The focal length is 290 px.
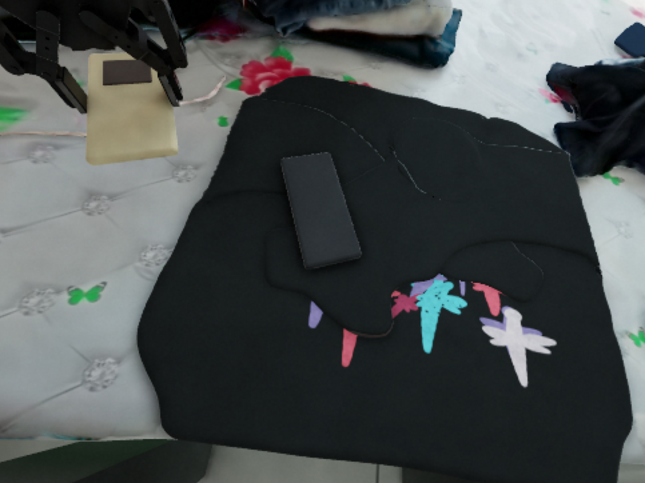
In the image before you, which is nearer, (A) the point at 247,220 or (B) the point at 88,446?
(A) the point at 247,220

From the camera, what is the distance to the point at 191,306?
337mm

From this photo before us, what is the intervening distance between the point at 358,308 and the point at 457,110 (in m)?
0.408

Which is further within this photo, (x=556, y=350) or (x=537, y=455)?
(x=556, y=350)

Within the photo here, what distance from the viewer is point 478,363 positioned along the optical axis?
31.2 cm

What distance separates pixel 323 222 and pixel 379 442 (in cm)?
24.8

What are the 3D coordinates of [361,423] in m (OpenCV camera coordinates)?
(0.042, 0.185, 0.289)

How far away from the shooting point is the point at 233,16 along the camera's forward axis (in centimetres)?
58.7

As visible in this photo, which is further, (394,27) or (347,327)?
(394,27)

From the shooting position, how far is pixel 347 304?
0.336m

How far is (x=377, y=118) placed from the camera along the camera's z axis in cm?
47.1

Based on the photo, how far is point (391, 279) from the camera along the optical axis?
0.348m

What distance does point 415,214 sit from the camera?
0.388 metres

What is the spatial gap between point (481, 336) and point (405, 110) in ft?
1.249

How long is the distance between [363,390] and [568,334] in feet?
0.892

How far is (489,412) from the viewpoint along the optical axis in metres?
0.291

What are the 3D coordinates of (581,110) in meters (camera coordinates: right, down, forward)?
(0.540, -0.274, 0.528)
